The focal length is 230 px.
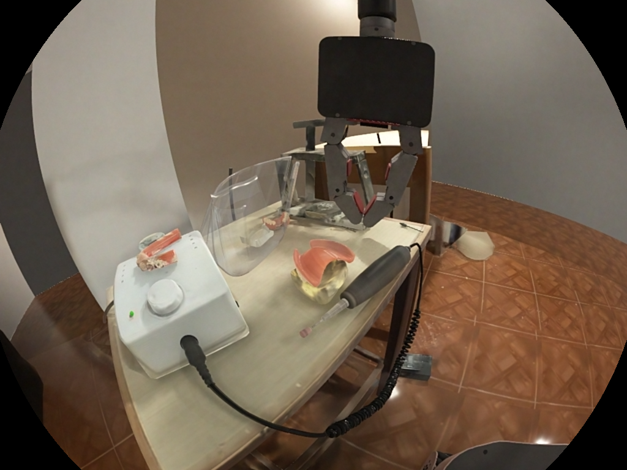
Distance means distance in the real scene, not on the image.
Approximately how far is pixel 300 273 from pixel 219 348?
0.355ft

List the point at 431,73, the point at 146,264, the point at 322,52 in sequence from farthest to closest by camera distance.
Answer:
1. the point at 322,52
2. the point at 431,73
3. the point at 146,264

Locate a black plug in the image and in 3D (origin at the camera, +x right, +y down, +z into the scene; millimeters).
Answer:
(194, 358), at (-96, 99, 147)

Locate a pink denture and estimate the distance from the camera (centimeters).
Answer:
(148, 254), 19.2 centimeters

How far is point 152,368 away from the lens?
0.144 meters

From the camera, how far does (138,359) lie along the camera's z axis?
138 mm

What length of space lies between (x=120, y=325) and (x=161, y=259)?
7.3 centimetres

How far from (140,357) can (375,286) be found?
235mm

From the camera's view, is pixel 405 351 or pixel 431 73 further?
pixel 405 351

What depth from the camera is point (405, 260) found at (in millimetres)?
250

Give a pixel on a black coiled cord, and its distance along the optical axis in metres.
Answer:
(351, 421), 0.150 metres

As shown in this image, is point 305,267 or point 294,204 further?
point 294,204

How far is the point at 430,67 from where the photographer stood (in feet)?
0.630

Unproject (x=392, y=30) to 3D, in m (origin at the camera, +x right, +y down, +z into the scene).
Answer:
(0.096, -0.250, 0.186)

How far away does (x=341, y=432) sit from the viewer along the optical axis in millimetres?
136

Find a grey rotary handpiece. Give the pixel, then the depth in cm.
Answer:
(380, 279), 22.2 cm

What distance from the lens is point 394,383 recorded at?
0.232 metres

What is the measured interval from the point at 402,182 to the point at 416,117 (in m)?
0.087

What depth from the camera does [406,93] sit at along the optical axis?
0.219 metres

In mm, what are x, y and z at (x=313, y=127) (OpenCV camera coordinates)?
(1, -192, 377)

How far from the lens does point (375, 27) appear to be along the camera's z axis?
18.4 cm

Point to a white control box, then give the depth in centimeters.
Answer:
[217, 320], 18.0 centimeters
